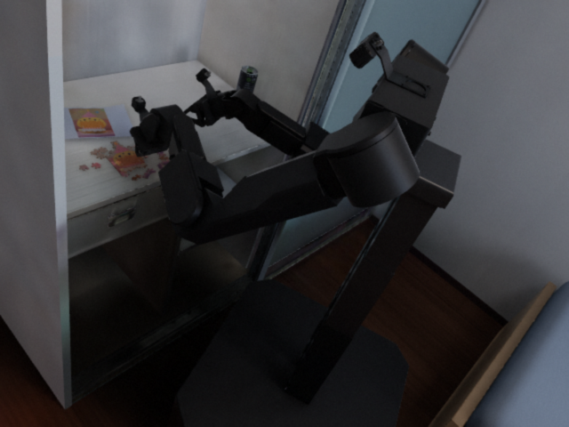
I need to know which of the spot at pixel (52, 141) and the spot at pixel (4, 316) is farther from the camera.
the spot at pixel (4, 316)
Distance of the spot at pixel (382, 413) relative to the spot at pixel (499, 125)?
1.23 meters
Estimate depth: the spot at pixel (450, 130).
2.13 meters
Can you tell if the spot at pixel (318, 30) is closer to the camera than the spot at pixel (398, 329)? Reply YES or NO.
YES
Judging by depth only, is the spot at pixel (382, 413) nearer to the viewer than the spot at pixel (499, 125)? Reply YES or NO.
YES
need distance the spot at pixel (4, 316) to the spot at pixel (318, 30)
1.34 meters
